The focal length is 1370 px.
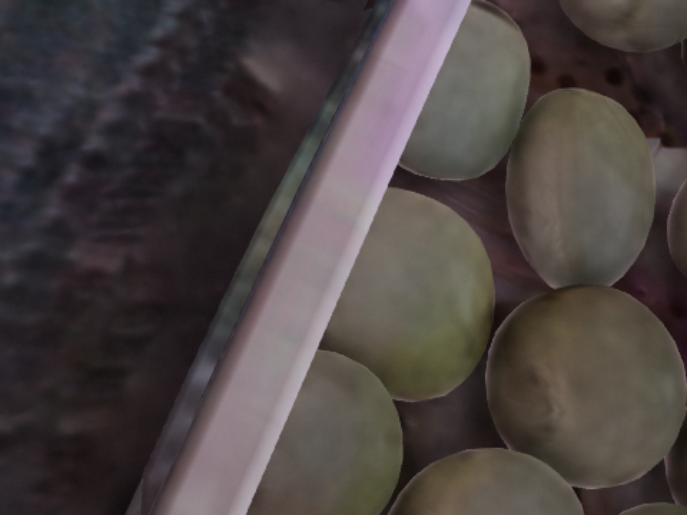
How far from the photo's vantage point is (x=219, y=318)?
407 mm

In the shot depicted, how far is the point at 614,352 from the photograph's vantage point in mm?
573

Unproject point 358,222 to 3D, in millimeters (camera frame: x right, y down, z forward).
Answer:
(4, -8, 330)

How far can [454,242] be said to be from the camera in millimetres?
571

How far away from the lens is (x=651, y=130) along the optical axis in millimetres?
719

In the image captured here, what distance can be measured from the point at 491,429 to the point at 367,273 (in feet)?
0.383

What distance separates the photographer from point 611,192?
0.615m

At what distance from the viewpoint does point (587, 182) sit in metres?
0.610

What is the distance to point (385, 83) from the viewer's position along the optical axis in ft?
1.144

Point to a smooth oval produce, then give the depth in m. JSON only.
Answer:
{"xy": [553, 195], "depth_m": 0.613}

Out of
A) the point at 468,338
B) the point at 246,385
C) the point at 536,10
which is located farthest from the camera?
the point at 536,10

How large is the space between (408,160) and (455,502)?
170 mm

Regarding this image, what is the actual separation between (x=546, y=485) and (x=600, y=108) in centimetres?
18.2

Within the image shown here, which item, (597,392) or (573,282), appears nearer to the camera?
(597,392)

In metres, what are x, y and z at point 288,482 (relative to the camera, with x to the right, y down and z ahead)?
(-0.021, 0.086, 0.521)

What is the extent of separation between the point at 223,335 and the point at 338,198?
9.0 cm

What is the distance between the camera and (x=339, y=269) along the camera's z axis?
323mm

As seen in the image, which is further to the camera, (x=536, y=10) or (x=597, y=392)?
(x=536, y=10)
